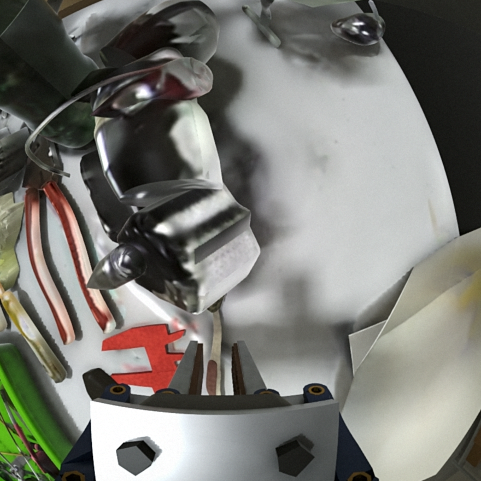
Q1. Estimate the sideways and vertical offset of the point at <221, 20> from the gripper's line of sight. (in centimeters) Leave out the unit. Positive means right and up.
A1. (+0.3, +27.3)

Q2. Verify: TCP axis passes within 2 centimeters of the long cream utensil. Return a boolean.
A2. false

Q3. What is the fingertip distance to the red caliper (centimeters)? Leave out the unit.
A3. 7.2

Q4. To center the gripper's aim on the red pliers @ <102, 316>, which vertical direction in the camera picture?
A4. up

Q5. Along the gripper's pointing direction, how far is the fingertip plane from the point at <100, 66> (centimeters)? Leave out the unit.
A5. 4.7

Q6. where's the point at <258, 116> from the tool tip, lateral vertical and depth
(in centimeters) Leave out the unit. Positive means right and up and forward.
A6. (+3.2, +16.2, +4.6)

